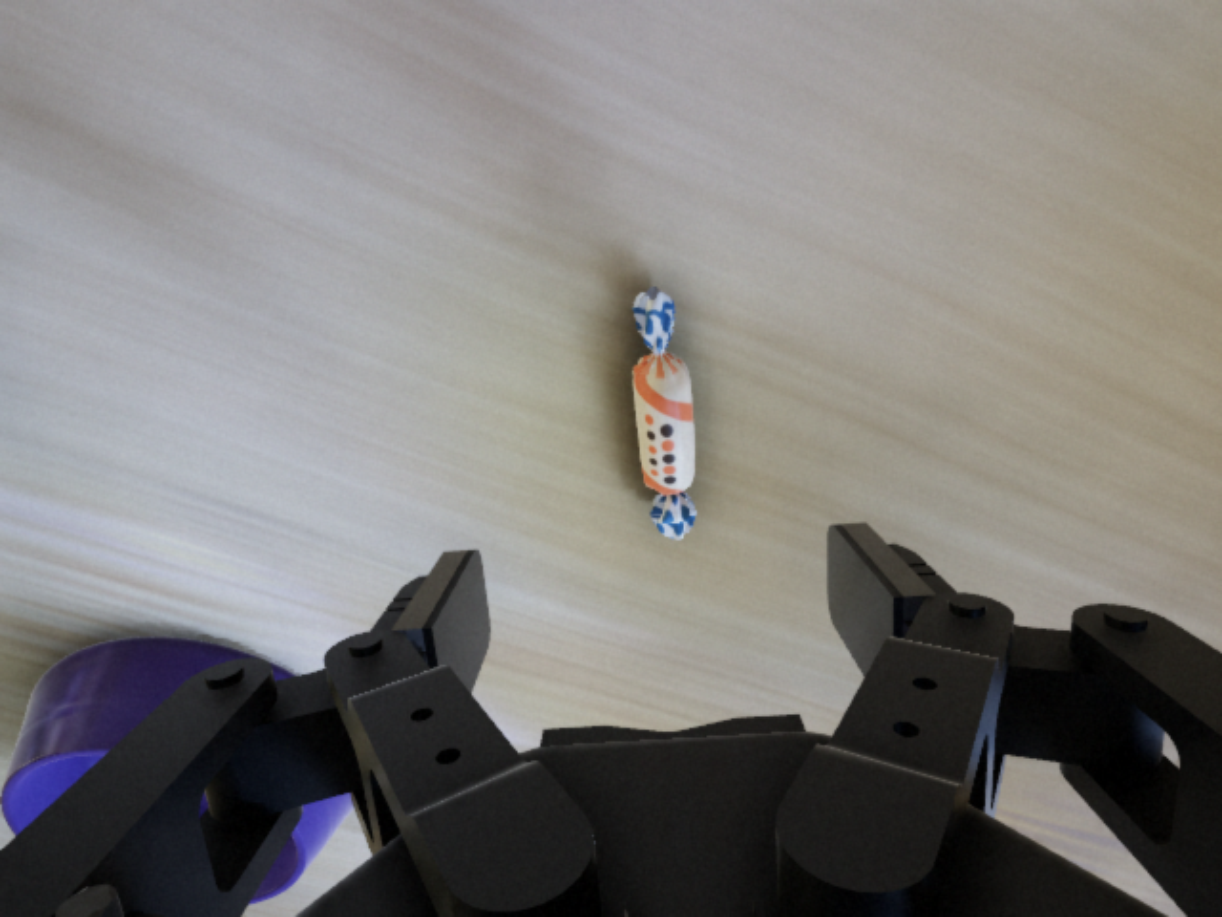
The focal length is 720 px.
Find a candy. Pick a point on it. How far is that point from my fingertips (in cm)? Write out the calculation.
Where the fingertips would meet: pixel (655, 577), depth: about 15.3 cm
Candy: pixel (669, 377), depth: about 17.2 cm
Forward = object depth - fingertip depth = 17.2 - 15.3 = 1.9 cm
Right of the fingertips: about 0.5 cm
Down from the fingertips: about -4.5 cm
Total distance = sqrt(forward^2 + right^2 + down^2) = sqrt(1.9^2 + 0.5^2 + (-4.5)^2) = 4.9 cm
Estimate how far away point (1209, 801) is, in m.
0.076
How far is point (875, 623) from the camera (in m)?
0.121
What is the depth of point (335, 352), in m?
0.185
